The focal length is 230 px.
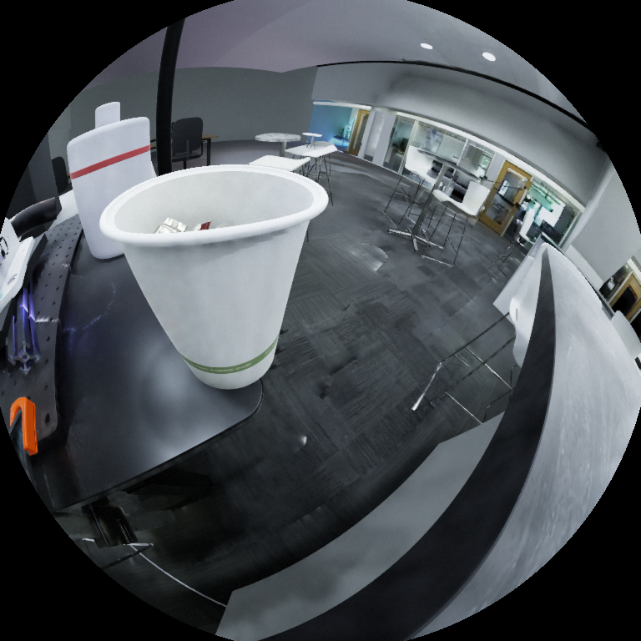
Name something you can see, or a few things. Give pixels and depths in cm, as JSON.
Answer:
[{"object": "white paper cup", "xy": [193, 220], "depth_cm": 10.7}]

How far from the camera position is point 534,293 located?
688mm

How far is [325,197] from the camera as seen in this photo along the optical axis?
0.08 metres

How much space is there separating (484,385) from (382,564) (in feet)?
4.61

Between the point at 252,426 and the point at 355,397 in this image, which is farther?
the point at 355,397

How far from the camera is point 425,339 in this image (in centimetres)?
146.1

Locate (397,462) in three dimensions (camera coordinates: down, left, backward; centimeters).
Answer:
(67.1, -36.4, -89.2)

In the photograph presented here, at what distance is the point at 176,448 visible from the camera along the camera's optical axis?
0.321 feet

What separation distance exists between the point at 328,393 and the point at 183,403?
1.02 meters

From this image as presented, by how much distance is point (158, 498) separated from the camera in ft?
1.86

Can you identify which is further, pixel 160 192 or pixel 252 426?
pixel 252 426

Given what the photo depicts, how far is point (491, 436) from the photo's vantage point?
572 mm

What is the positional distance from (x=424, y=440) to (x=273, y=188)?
4.095ft

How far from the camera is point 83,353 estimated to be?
11.2 centimetres

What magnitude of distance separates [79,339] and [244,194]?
7.33 inches

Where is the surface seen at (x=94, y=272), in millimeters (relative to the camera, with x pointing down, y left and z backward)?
(-55, 259, -167)

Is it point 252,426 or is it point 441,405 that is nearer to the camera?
point 252,426

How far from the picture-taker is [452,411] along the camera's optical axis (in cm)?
111.9
